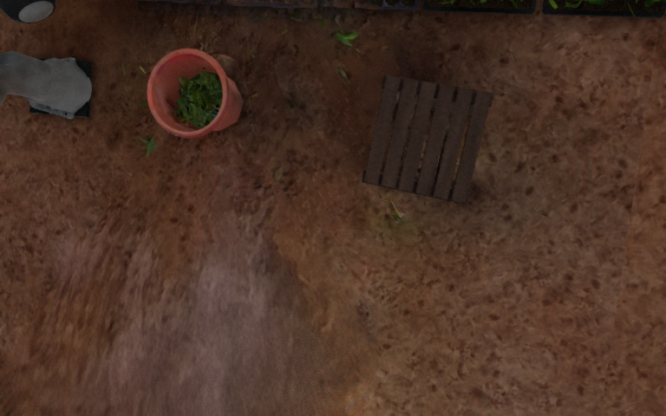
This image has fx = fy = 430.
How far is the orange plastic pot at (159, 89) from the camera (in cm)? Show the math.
True size ~ 22.4 cm
Opposite edges: (170, 52), (210, 131)
Size in the image = sqrt((210 - 170)**2 + (131 - 52)**2) = 89 px
Distance = focal length * true size / size in the image = 430 * 22.4 / 89 = 108.2 cm
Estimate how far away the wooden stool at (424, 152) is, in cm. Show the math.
True size ~ 25.6 cm
Opposite edges: (415, 194), (439, 84)
Size in the image = sqrt((439 - 415)**2 + (194 - 84)**2) = 113 px
Distance = focal length * true size / size in the image = 430 * 25.6 / 113 = 97.4 cm
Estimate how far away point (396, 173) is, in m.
1.00
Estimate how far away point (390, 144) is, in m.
1.00
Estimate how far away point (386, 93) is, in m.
0.99
